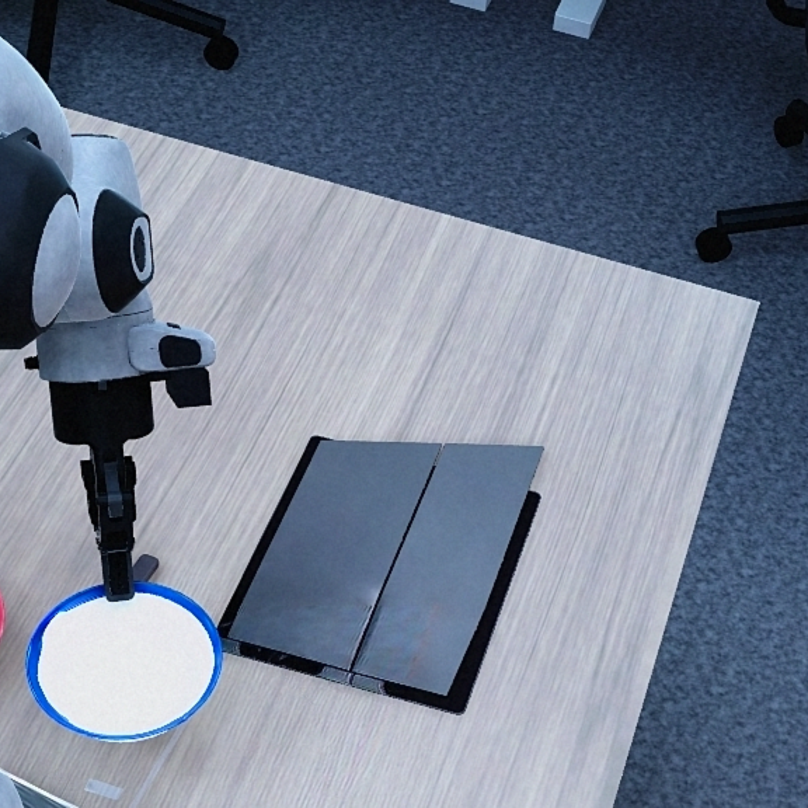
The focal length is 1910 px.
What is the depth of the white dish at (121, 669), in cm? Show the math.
Physical size ≈ 14.4 cm
Edge pixels: (38, 704), (210, 617)
Size in the image = √((210 - 38)² + (704 - 617)²) = 193 px
Depth = focal length · physical size / size in the image = 1910 · 14.4 / 193 = 142.5 cm
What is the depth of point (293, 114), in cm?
325.6
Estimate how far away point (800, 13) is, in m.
2.847
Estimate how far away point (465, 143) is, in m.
3.252
